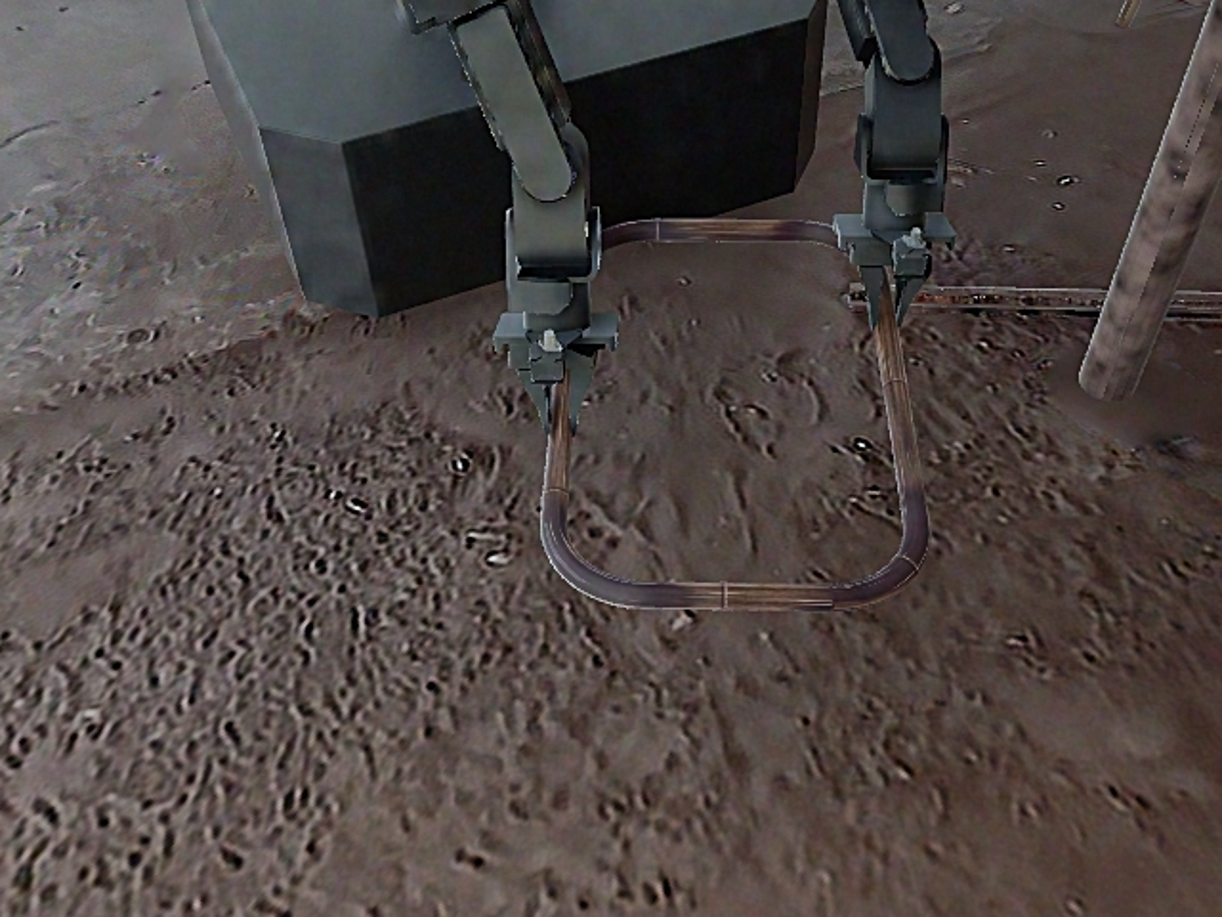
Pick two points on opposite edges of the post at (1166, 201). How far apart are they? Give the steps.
Physical span: about 5.2 cm
Edge pixels: (1144, 194), (1204, 215)
Apparent span = sqrt((1204 - 1144)^2 + (215 - 194)^2) = 64 px
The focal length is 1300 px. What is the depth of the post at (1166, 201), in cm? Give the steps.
Depth = focal length * physical span / apparent span = 1300 * 5.2 / 64 = 105.6 cm
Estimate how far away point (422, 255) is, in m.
1.299
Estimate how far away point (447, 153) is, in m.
1.232
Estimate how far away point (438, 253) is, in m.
1.306
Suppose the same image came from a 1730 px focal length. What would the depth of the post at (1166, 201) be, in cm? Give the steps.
Depth = focal length * physical span / apparent span = 1730 * 5.2 / 64 = 140.6 cm
